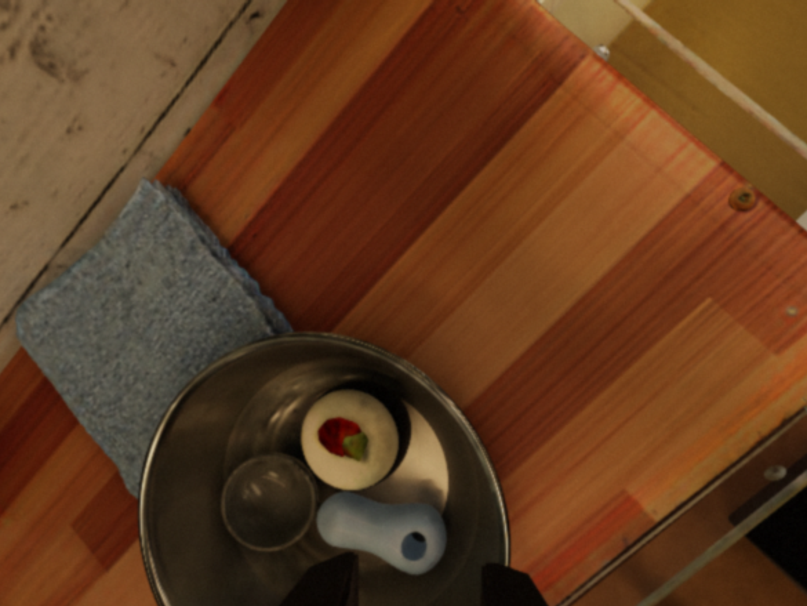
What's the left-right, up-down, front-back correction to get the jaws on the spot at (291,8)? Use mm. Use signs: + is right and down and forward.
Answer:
(-52, -183, +93)
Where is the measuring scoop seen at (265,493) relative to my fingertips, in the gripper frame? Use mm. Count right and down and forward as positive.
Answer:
(-63, +12, +67)
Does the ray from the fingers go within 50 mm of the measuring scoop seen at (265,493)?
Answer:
No
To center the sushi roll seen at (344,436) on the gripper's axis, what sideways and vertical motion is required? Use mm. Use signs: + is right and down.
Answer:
(-24, -24)
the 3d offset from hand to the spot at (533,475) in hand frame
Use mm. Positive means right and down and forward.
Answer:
(+43, -1, +56)
